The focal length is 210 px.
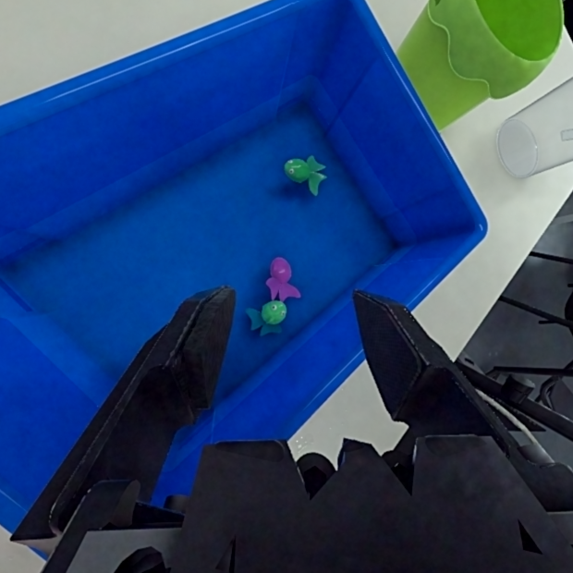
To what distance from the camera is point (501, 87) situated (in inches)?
6.16

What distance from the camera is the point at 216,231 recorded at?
183 millimetres

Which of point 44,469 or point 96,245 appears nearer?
point 44,469

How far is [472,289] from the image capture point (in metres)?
0.259

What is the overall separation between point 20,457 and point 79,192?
134mm

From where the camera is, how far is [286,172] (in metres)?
0.167

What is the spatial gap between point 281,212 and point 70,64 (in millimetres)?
189

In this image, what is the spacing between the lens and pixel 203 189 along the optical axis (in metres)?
0.180

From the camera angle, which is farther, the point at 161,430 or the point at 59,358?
the point at 59,358

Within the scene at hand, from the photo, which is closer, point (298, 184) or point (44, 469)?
point (44, 469)

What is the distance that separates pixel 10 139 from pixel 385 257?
10.03 inches

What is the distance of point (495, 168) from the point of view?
10.67 inches

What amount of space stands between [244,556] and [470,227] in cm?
20.9

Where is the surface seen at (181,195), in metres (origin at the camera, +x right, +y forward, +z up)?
(-0.085, 0.176, 0.077)

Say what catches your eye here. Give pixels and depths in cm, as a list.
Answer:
- green toy fish (303, 170): 16.7 cm
- pink toy fish (284, 270): 16.0 cm

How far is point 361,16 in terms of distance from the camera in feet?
0.418

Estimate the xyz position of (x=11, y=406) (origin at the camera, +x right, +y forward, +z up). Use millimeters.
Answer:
(-124, 103, -53)

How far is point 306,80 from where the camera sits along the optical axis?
0.177 meters
